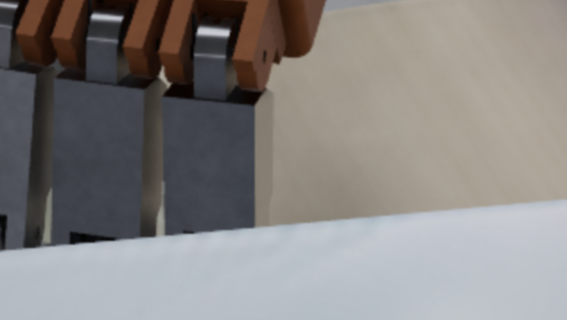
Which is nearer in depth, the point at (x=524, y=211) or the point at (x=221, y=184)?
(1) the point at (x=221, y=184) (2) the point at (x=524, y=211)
(2)

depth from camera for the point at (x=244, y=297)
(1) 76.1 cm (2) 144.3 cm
(1)

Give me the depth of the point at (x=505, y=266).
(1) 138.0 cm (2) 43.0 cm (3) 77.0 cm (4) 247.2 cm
(3)

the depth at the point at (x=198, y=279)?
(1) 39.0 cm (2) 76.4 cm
(2)

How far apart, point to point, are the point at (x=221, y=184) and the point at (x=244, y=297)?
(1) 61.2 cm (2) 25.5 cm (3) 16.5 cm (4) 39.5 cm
(3)

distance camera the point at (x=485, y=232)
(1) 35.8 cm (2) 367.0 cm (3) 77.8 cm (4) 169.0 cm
(3)

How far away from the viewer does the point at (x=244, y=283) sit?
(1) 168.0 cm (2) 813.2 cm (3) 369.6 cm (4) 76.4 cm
(4)

